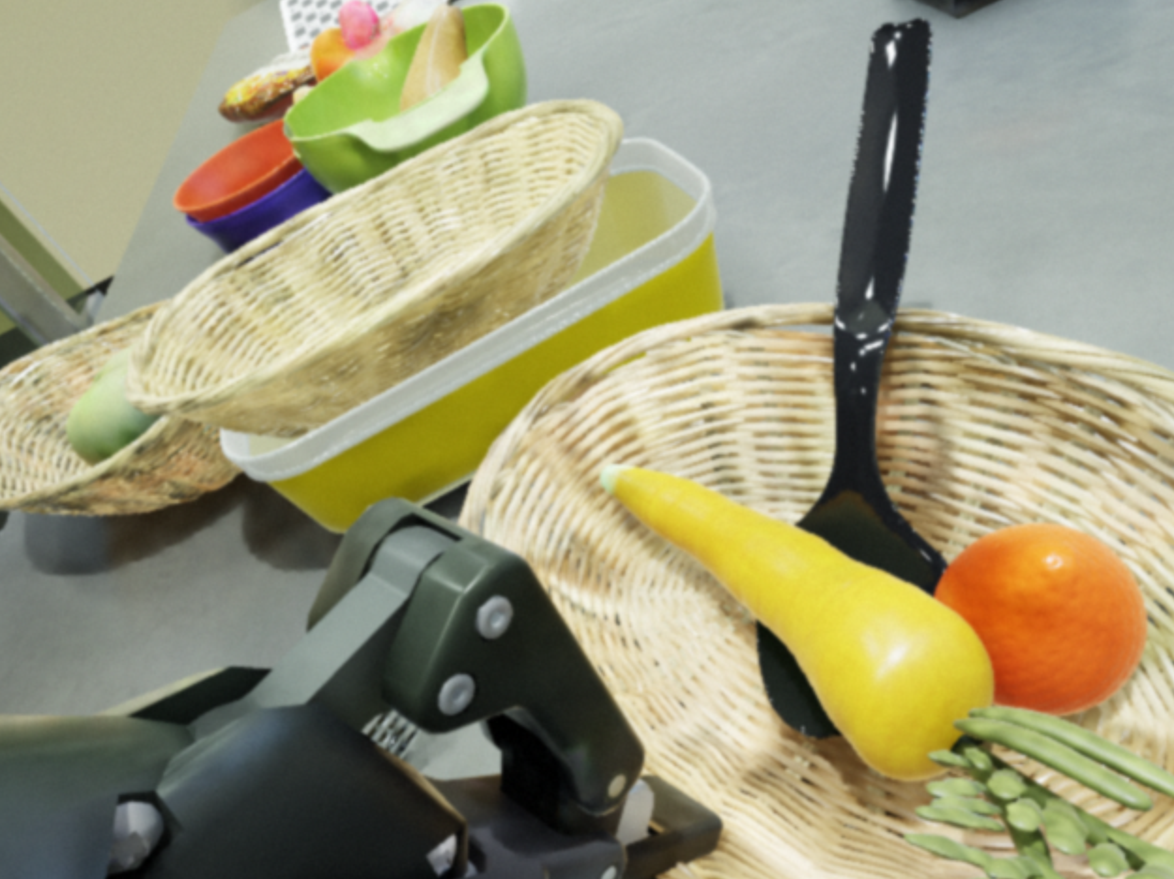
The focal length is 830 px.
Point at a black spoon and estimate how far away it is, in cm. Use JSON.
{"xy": [872, 284], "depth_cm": 24.3}
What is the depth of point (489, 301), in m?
0.323
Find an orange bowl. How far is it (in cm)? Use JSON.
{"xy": [237, 185], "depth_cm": 75.9}
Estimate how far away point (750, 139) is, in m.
0.515
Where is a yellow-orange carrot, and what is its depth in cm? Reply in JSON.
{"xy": [870, 635], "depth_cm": 17.9}
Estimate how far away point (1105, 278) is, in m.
0.325
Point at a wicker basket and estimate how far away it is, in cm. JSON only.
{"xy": [496, 265], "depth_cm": 30.8}
